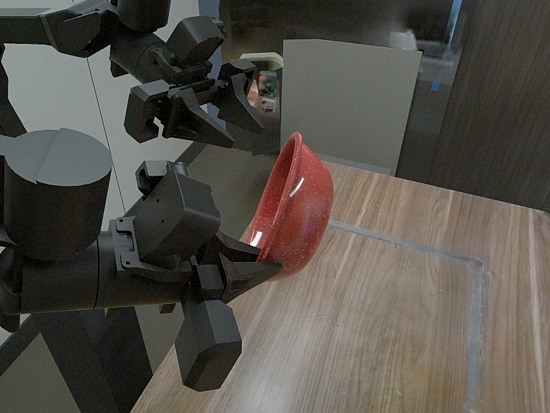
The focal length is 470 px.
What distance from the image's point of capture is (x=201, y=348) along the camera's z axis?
0.307m

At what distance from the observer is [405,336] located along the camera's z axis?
0.779 metres

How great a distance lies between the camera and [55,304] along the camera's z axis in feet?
1.044

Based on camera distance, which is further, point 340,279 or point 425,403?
point 340,279

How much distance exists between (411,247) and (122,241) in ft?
2.341

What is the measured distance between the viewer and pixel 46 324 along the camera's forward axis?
988 millimetres

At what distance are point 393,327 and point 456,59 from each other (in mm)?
1601

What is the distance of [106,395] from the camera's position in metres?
1.117

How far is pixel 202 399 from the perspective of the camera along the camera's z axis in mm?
691

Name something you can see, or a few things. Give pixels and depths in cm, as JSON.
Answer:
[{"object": "red bowl", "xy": [306, 195], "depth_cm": 41.1}]

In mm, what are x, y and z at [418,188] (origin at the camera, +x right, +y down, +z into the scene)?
(332, -43, 1090)

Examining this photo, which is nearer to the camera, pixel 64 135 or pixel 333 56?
pixel 64 135

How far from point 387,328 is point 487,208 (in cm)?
42.4

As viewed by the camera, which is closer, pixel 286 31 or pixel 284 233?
pixel 284 233

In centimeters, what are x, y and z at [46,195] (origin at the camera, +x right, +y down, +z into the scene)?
(-12.5, -0.6, 25.9)

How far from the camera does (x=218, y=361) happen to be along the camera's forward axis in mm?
312

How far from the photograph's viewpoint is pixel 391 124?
2.275 m

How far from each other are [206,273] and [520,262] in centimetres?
77.0
